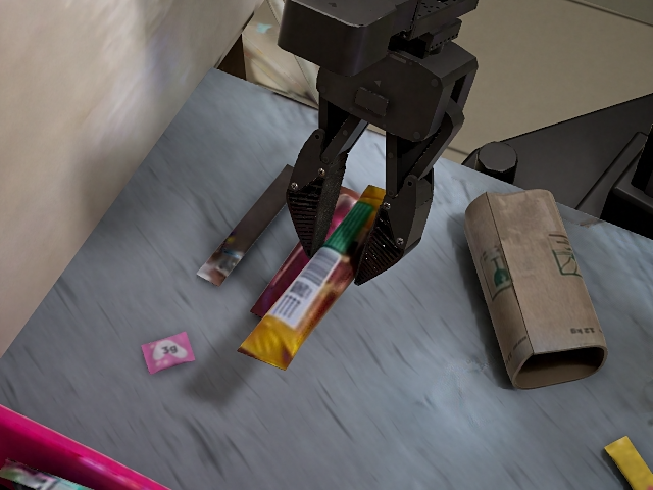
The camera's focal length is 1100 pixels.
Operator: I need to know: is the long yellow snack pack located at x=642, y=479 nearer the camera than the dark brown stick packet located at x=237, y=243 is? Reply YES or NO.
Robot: YES
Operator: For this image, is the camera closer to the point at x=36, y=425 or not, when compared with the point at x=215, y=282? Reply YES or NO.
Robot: YES
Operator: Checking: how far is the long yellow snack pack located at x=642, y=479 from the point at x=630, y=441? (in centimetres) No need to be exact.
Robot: The point at x=630, y=441 lies at a distance from the long yellow snack pack located at x=642, y=479 of about 3cm.
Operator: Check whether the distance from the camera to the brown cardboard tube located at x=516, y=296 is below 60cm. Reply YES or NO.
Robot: NO
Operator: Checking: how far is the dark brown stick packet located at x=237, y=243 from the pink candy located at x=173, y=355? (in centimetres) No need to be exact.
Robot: Between the dark brown stick packet located at x=237, y=243 and the pink candy located at x=173, y=355, the distance is 11cm.
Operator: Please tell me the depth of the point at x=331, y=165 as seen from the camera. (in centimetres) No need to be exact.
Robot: The point at x=331, y=165 has a depth from the camera of 71cm.
